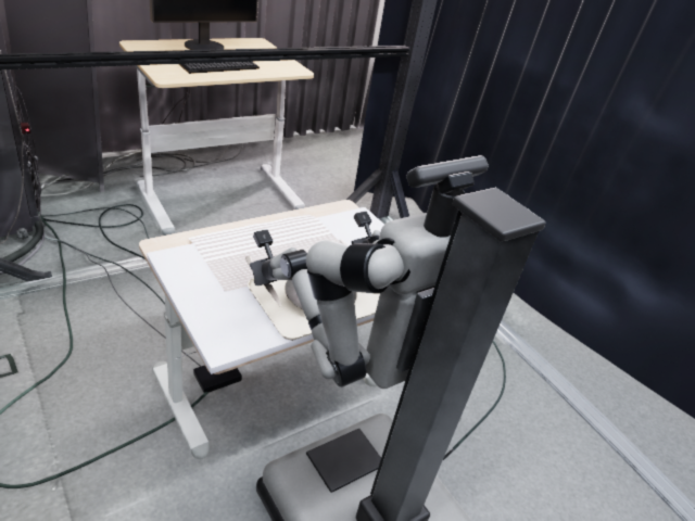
<question>Tell me the distance from the camera to the point at (x=527, y=127).
Options: 2.64 m | 1.34 m</question>
<answer>2.64 m</answer>
<question>Camera distance of the point at (x=349, y=435)?
Options: 0.46 m | 1.79 m | 0.23 m | 0.91 m</question>
<answer>1.79 m</answer>
<question>At what distance from the camera does the point at (x=559, y=50) appear?
Options: 2.42 m | 1.72 m | 1.22 m | 0.87 m</question>
<answer>2.42 m</answer>
<question>Does the camera see the point at (x=572, y=477) from a shorter distance than the point at (x=297, y=179)?
Options: Yes | No</question>
<answer>Yes</answer>
<question>Which has the lower depth value, the point at (x=691, y=300) or the point at (x=137, y=445)?
Options: the point at (x=691, y=300) | the point at (x=137, y=445)</question>
<answer>the point at (x=137, y=445)</answer>
